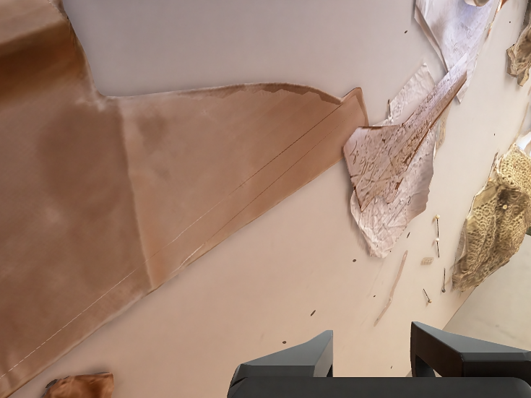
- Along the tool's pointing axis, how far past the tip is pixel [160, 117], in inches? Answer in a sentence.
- Moving straight along its axis, the tool tip reaches the level of pixel [160, 117] after 5.2 inches.
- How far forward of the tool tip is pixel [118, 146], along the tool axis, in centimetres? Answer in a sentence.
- Along the gripper's pointing direction, pixel [118, 146] lies ahead of the fingertips by 11.2 centimetres.
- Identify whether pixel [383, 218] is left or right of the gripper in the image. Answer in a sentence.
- Aligning the TCP with pixel [383, 218] requires a shift to the right.
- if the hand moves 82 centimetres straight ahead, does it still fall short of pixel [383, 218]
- Nope.
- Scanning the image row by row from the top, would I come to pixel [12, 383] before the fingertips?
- Nope.
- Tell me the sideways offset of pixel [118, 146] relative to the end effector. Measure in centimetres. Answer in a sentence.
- I need to move sideways to line up with pixel [118, 146], and the move is 12.7 centimetres left.
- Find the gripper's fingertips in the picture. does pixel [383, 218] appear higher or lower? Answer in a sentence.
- Pixel [383, 218] is higher in the picture.
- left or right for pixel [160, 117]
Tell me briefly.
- Relative to the gripper, pixel [160, 117] is on the left.
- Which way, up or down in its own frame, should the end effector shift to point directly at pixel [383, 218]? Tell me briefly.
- It's down in the gripper's frame.
